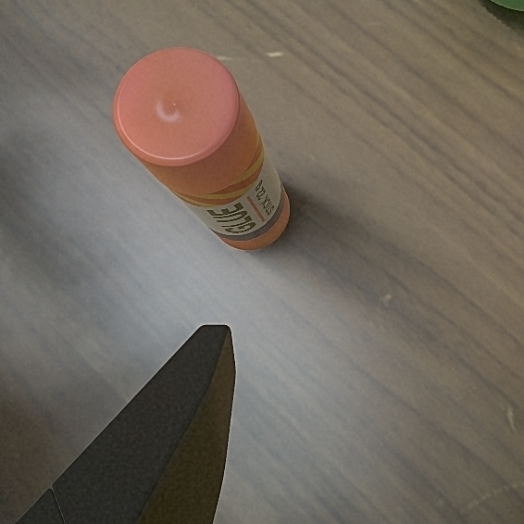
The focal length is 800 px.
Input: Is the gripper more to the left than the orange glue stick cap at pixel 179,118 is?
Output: nope
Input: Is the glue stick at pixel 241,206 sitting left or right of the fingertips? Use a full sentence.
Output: Relative to the gripper, the glue stick at pixel 241,206 is on the left.
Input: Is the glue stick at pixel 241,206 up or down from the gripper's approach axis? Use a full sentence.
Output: To aim directly at the glue stick at pixel 241,206, the end effector must shift, in its own frame, down.
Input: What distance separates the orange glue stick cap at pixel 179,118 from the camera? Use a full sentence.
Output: The depth at the orange glue stick cap at pixel 179,118 is 6.6 in.
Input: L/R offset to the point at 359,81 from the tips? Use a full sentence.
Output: The lateral move that lines the hand up with the point at 359,81 is 0.4 in left.
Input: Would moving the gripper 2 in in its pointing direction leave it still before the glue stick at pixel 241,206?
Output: yep
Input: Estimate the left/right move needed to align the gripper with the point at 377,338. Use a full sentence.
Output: To line the gripper up with the point at 377,338, it needs to move 0.2 in left.
